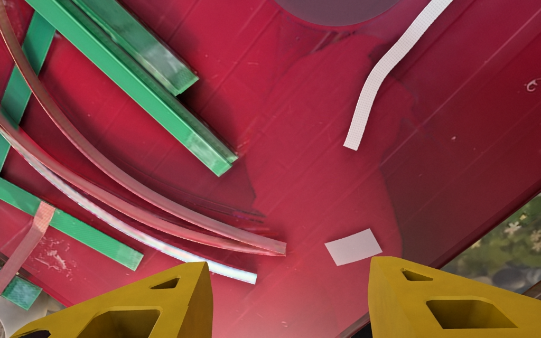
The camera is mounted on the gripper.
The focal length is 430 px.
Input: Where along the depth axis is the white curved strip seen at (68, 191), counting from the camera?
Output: The z-distance from the camera to the white curved strip seen at (68, 191) is 11.2in.
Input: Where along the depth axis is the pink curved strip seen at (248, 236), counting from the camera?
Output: The z-distance from the camera to the pink curved strip seen at (248, 236) is 11.3in.
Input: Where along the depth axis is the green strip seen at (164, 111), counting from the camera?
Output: The z-distance from the camera to the green strip seen at (164, 111) is 10.2in.
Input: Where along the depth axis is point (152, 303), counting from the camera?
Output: The z-distance from the camera to point (152, 303) is 2.8in.
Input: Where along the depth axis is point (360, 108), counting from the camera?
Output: The z-distance from the camera to point (360, 108) is 9.6in.
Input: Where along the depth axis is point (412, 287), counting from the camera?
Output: The z-distance from the camera to point (412, 287) is 2.9in.
